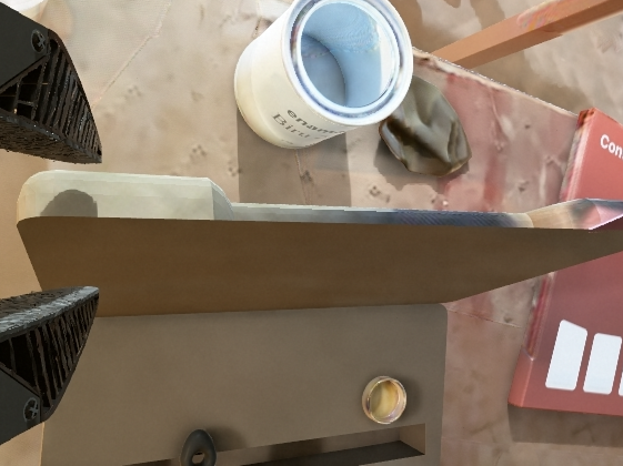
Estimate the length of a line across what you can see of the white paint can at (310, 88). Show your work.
Real span ≈ 15.8 cm
Endpoints: (260, 137), (394, 7)
Span in pixels = √((394 - 260)² + (137 - 7)²) = 187 px
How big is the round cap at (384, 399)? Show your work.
Real span ≈ 3.8 cm
Endpoints: (374, 420), (394, 379)
Span in pixels = √((394 - 374)² + (420 - 379)²) = 46 px
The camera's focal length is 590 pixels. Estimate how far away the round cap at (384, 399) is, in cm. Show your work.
Depth = focal length · real span / span in pixels = 590 · 3.8 / 46 = 48.7 cm
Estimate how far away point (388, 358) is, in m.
0.51
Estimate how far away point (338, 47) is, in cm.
54.3
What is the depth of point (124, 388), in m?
0.42
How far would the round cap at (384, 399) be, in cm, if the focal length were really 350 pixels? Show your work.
Depth = focal length · real span / span in pixels = 350 · 3.8 / 46 = 28.9 cm
